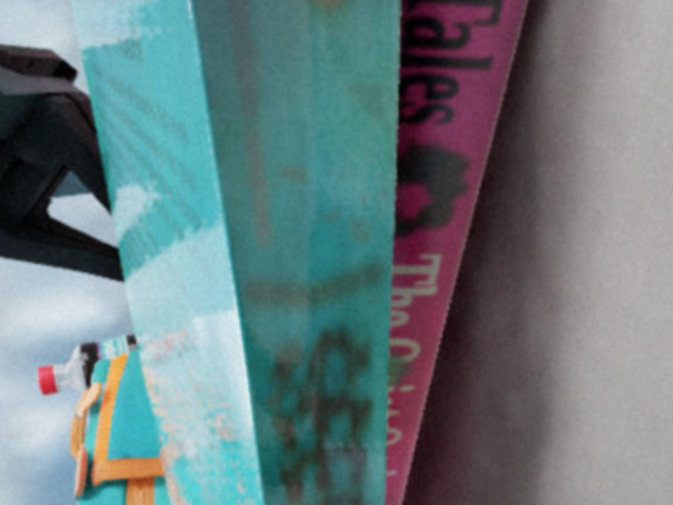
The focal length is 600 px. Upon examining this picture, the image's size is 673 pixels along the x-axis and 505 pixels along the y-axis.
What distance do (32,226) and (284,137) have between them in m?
0.207

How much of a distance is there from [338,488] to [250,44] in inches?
2.68

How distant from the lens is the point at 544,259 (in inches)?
4.02

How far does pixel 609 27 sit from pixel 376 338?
54 millimetres

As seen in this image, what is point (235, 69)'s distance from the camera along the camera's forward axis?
0.224 ft

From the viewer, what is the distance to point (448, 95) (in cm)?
9.8

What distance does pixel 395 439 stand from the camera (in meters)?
0.148

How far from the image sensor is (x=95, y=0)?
14.1 cm

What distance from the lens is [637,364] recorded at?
3.41 inches

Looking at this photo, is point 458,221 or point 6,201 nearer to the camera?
point 458,221

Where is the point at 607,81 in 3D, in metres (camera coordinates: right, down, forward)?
(0.038, -0.024, 0.084)

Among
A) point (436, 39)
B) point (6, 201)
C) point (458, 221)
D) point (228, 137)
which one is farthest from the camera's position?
point (6, 201)

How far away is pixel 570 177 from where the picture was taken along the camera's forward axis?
0.094 metres

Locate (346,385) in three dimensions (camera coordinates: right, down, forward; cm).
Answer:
(0.2, 2.0, 8.9)

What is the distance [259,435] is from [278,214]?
0.032m

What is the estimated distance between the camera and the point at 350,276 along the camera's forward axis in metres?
0.083

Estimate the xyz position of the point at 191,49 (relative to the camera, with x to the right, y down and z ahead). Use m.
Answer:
(-0.016, -0.022, 0.068)

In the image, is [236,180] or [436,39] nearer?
[236,180]

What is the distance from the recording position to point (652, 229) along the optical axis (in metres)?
0.081

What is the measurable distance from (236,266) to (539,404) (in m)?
0.066

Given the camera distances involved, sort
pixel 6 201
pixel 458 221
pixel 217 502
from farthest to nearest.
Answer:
pixel 6 201
pixel 217 502
pixel 458 221

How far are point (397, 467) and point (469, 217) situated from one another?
0.077m

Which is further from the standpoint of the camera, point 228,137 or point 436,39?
point 436,39
